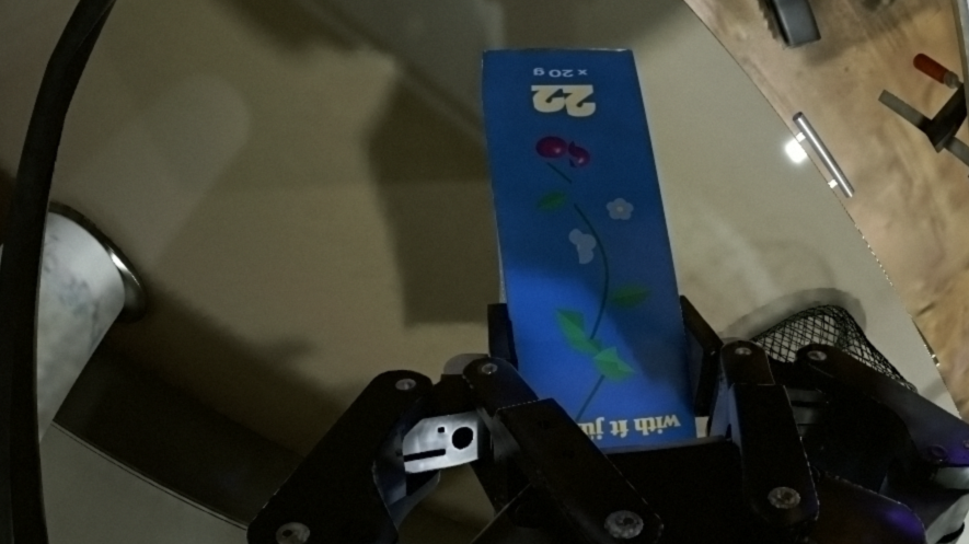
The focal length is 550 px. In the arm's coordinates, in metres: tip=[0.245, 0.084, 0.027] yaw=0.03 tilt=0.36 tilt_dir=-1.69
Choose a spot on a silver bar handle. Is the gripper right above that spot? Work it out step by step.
Silver bar handle: at (800, 117)
Where the gripper would land: (576, 263)
Offset right in the picture ≈ 0.248 m
Offset up in the picture ≈ -0.058 m (as if seen from straight overhead; perspective puts the point's pixel above the landing spot)
Picture right, in the arm's axes = (cos(yaw), sin(yaw)) = (cos(0.03), sin(0.03)) = (1.000, 0.030)
Picture up, in the arm's axes = (-sin(yaw), cos(yaw)) = (-0.030, 1.000)
Move = offset right × picture right + offset up × picture up = 0.248 × (1.000, 0.030) + (-0.058) × (-0.030, 1.000) = (0.250, -0.051) m
Target = tip + move = (0.245, 0.084) + (0.250, -0.051) = (0.495, 0.033) m
Length of the move = √(0.250² + (-0.051)²) = 0.255 m
Lined up (within 0.02 m)? 0.255 ≥ 0.02, so no
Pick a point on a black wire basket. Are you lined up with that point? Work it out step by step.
Black wire basket: at (770, 331)
Where the gripper would land: (576, 263)
Offset right in the picture ≈ 0.208 m
Offset up in the picture ≈ -0.207 m
Picture right, in the arm's axes = (cos(yaw), sin(yaw)) = (cos(0.03), sin(0.03)) = (1.000, 0.030)
Picture up, in the arm's axes = (-sin(yaw), cos(yaw)) = (-0.030, 1.000)
Move = offset right × picture right + offset up × picture up = 0.208 × (1.000, 0.030) + (-0.207) × (-0.030, 1.000) = (0.214, -0.201) m
Target = tip + move = (0.245, 0.084) + (0.214, -0.201) = (0.459, -0.117) m
Length of the move = √(0.214² + (-0.201)²) = 0.294 m
Lined up (within 0.02 m)? 0.294 ≥ 0.02, so no
